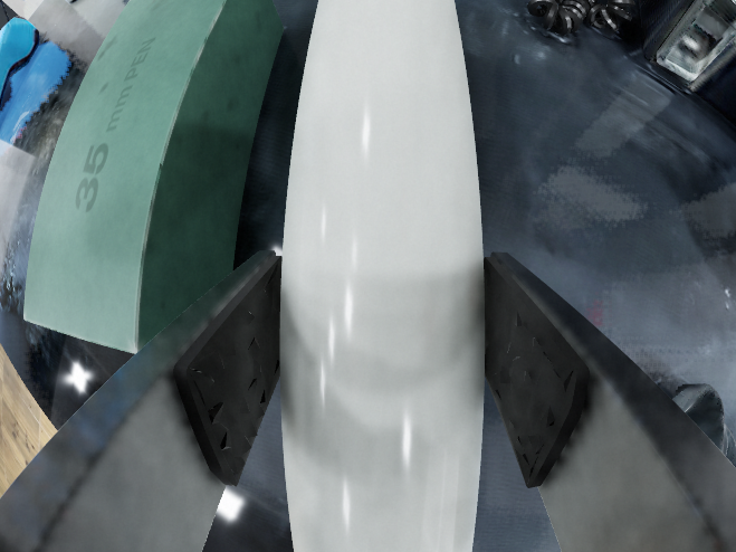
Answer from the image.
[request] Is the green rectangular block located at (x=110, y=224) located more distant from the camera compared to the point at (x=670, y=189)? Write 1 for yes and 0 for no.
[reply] 0
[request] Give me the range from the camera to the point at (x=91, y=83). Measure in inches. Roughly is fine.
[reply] 4 in.
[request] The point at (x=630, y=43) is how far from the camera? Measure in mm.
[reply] 122 mm.
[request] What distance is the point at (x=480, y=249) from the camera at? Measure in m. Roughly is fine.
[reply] 0.06 m.
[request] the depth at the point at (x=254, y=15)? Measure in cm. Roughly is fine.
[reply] 11 cm.
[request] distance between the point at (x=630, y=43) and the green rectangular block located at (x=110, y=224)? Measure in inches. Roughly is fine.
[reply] 10 in.
